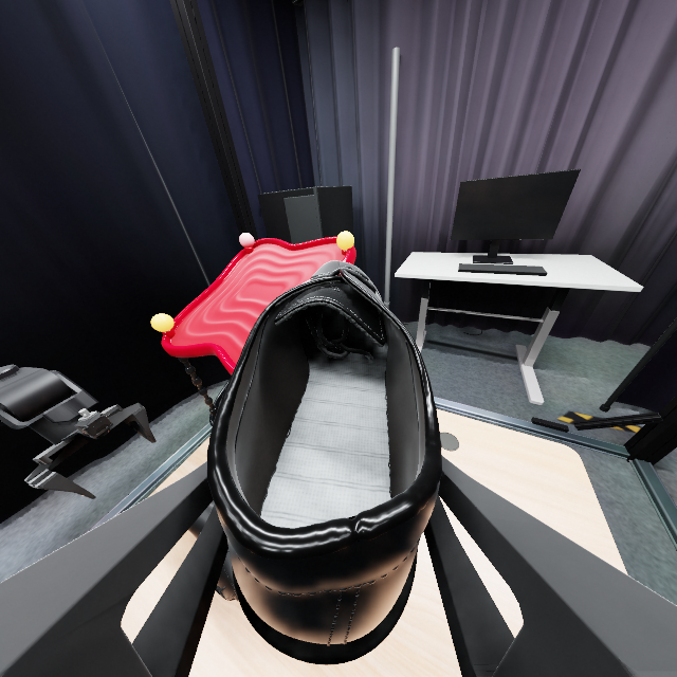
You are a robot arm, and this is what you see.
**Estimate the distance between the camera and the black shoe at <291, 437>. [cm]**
about 12.3 cm

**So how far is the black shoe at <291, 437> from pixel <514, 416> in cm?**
about 165.7 cm

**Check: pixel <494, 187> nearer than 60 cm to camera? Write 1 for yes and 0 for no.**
0

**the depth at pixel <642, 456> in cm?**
about 102.2 cm

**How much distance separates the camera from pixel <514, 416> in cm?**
about 131.9 cm

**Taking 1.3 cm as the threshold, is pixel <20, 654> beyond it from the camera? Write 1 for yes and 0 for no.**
1

